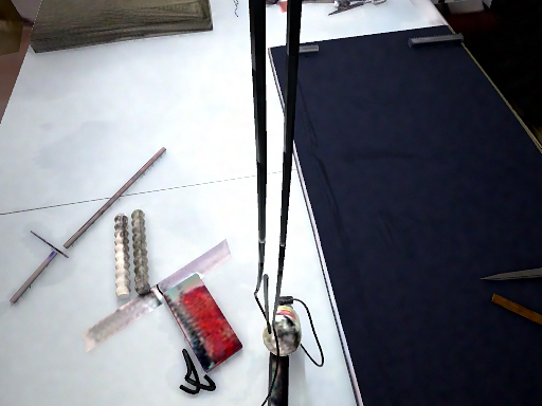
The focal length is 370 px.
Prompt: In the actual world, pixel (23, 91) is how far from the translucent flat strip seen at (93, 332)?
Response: 1.019 m

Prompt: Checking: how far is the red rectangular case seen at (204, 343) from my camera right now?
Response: 0.841 m

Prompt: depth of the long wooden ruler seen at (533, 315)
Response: 0.836 m

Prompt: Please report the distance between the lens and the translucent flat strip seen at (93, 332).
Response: 0.883 m

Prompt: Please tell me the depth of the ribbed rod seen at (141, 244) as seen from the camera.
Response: 0.976 m

